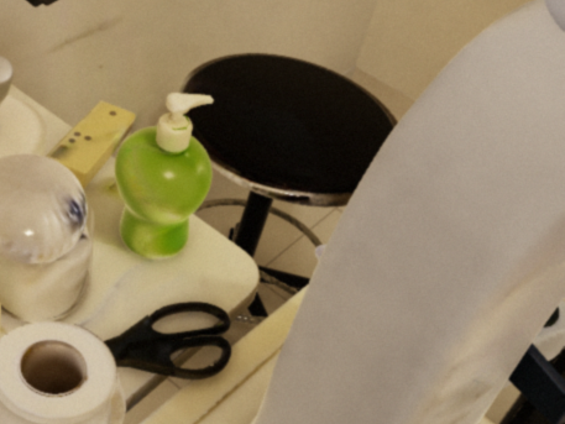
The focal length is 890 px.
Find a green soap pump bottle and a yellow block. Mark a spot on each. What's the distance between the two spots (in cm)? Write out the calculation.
Green soap pump bottle: at (155, 221), depth ≈ 73.7 cm
Yellow block: at (78, 158), depth ≈ 82.2 cm
Difference in the image plane ≈ 9.0 cm
Depth difference = 82.2 - 73.7 = 8.5 cm
Distance = √(difference in the image plane² + depth difference²) = √(9.0² + 8.5²) = 12.4 cm
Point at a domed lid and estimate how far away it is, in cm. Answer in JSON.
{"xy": [5, 193], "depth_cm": 64.7}
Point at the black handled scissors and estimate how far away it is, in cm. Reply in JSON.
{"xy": [144, 339], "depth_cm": 69.3}
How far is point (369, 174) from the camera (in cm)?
48.2
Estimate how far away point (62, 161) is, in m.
0.815
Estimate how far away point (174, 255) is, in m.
0.782
